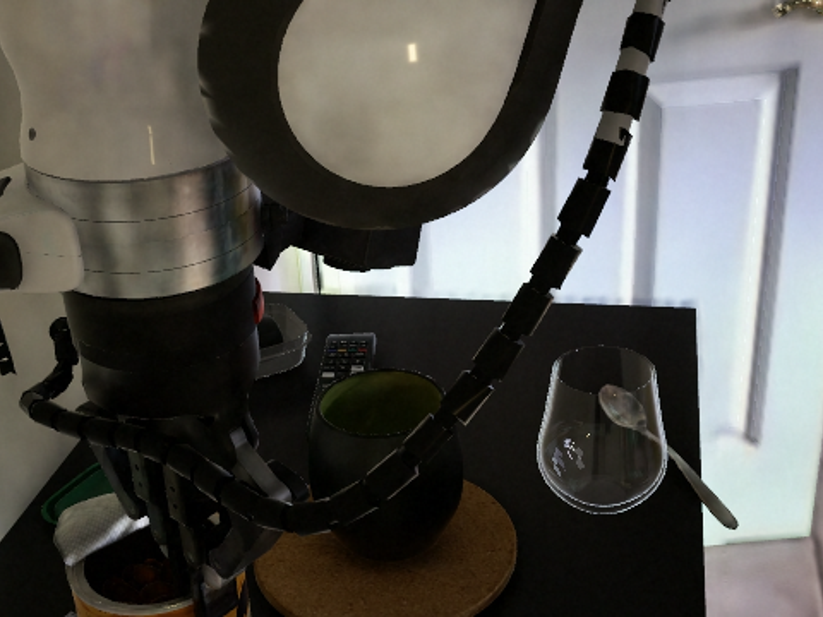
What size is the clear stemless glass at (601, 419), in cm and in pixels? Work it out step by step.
Actual size: about 11.9 cm
Edge pixels: (601, 344), (601, 513)
Size in pixels = 513 - 344 = 169 px
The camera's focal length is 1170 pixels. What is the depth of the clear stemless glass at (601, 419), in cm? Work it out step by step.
Depth = focal length * actual size / size in pixels = 1170 * 11.9 / 169 = 82.4 cm
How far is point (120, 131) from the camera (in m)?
0.400
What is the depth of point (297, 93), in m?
0.307
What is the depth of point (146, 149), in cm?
40.3
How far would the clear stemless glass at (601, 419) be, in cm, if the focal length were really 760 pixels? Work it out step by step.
Depth = focal length * actual size / size in pixels = 760 * 11.9 / 169 = 53.5 cm
